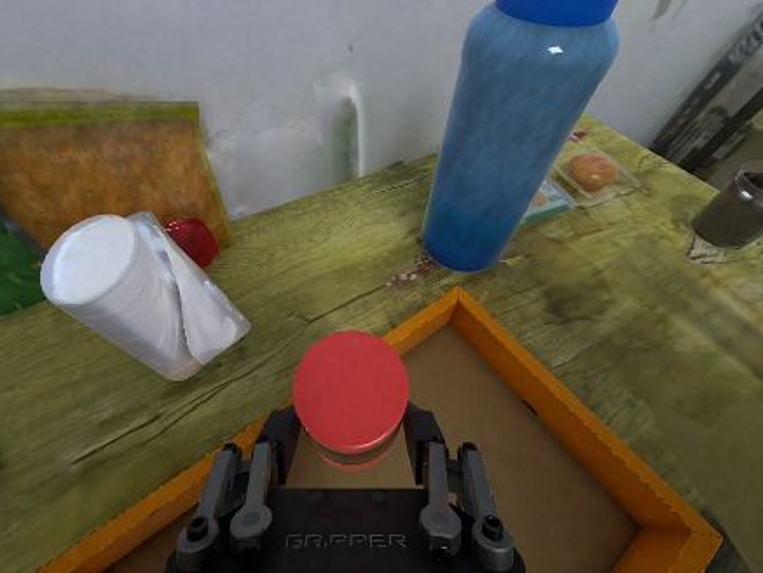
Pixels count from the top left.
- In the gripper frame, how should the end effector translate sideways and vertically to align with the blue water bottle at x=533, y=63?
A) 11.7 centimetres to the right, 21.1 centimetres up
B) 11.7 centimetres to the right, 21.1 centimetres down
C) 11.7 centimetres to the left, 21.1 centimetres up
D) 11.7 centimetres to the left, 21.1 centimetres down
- A) 11.7 centimetres to the right, 21.1 centimetres up
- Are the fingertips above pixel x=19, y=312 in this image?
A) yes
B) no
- B) no
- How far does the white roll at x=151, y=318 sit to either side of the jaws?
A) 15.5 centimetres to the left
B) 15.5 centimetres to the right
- A) 15.5 centimetres to the left
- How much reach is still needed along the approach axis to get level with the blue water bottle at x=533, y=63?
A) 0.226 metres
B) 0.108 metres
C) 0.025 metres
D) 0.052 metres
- C) 0.025 metres
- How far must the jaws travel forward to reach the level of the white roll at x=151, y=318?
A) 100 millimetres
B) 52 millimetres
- B) 52 millimetres
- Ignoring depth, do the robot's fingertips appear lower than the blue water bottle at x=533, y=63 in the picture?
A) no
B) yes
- B) yes
